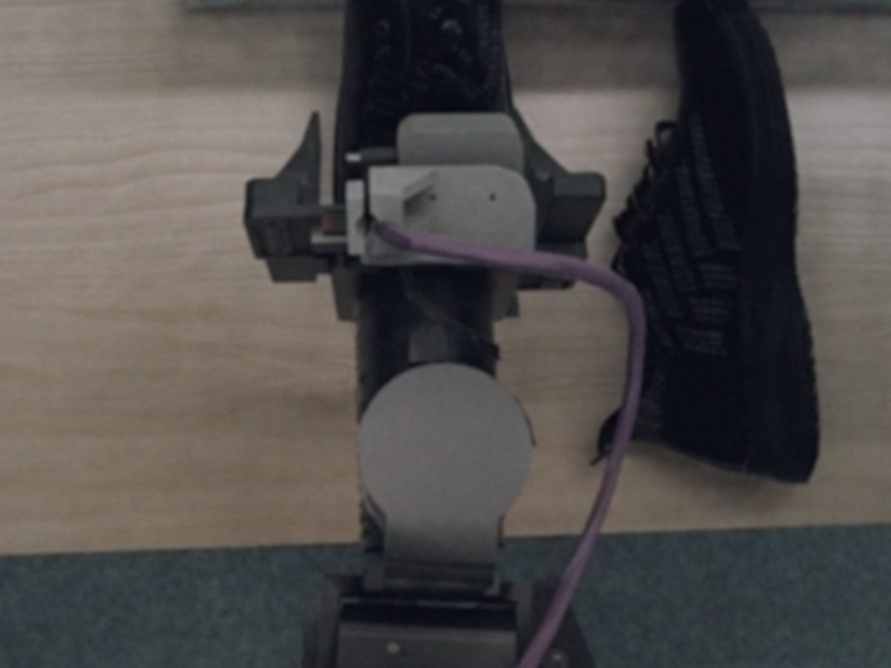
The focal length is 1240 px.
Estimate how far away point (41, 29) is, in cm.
69.3
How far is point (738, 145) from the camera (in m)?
0.62
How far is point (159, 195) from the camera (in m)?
0.70
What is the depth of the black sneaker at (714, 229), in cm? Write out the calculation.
Real span ≈ 9.8 cm
Endpoints: (617, 238), (797, 222)
Span in the image = √((797 - 617)² + (238 - 222)²) = 181 px
Distance from the camera = focal length · real span / span in the image = 1240 · 9.8 / 181 = 67.1 cm
